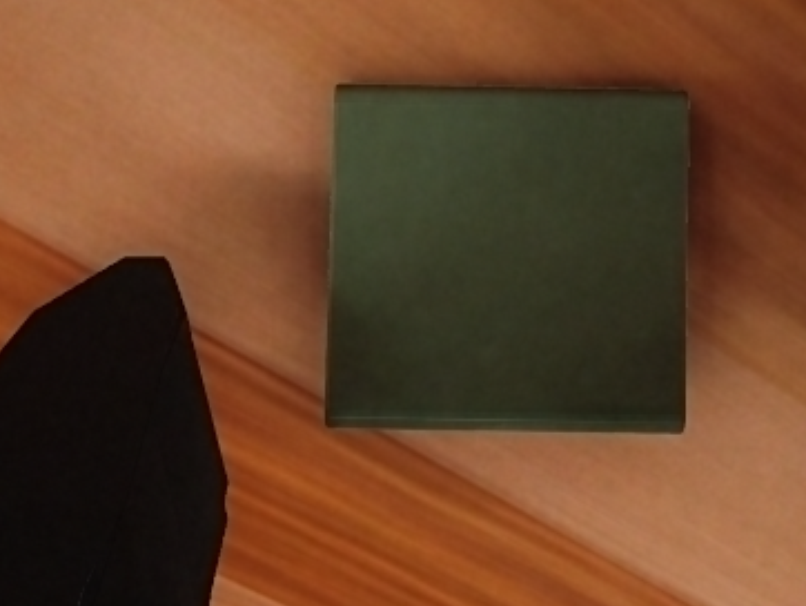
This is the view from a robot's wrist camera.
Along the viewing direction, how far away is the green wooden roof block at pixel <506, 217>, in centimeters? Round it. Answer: About 11 cm from the camera.
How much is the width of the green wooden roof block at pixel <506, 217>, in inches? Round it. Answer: Roughly 1 in.
